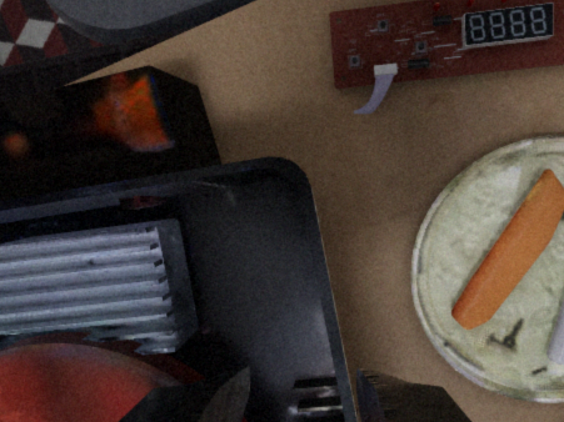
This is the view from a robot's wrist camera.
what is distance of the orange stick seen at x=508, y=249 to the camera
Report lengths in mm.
Around 223 mm.

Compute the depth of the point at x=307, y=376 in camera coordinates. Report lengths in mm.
Around 197 mm.

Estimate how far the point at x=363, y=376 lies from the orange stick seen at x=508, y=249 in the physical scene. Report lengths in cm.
Around 16.4 cm.

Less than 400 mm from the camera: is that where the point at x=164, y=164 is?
Yes.

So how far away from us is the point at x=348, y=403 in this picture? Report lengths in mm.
Around 150 mm.

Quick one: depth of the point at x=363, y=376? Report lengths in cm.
Around 9.6 cm.

